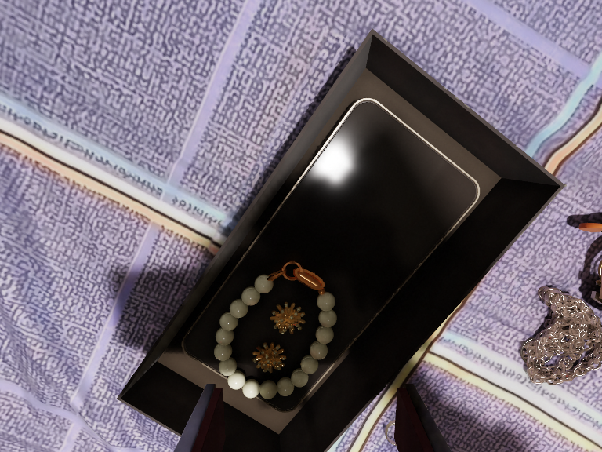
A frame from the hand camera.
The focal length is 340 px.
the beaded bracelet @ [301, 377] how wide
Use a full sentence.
The span of the beaded bracelet @ [301, 377] from edge to edge is 5.6 cm.

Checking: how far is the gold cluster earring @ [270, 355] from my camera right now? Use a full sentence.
The camera is separated from the gold cluster earring @ [270, 355] by 18.4 cm.

